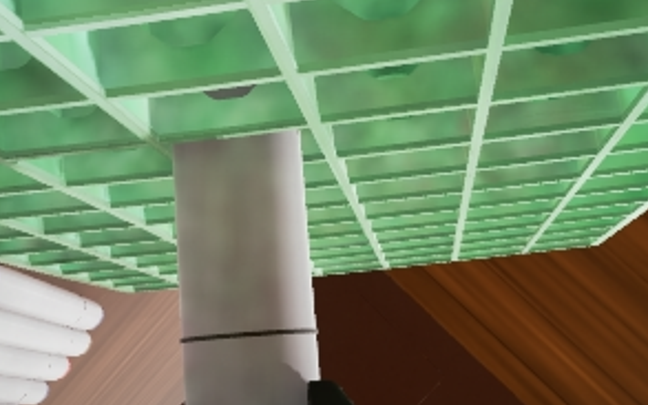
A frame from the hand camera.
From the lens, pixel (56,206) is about 15.2 centimeters away.
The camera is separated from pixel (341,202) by 16.7 centimeters.
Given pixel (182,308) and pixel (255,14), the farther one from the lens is pixel (182,308).
